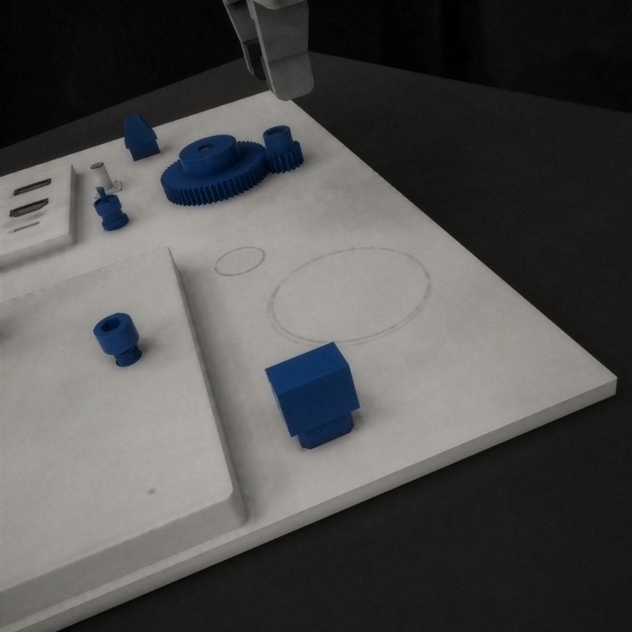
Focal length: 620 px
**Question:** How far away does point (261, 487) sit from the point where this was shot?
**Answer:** About 173 mm.

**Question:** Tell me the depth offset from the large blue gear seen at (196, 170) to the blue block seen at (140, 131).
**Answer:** The blue block seen at (140, 131) sits 68 mm further back.

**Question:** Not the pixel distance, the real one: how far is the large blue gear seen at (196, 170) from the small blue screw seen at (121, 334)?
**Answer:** That's roughly 163 mm.

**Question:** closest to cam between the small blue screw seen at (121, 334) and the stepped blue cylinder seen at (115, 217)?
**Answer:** The small blue screw.

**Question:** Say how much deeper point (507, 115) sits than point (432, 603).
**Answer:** Around 220 mm deeper.

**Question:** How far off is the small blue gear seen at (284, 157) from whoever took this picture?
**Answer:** It's about 343 mm away.

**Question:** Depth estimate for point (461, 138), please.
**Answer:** Depth: 352 mm.

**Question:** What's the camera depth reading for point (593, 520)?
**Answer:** Point (593, 520) sits about 153 mm away.

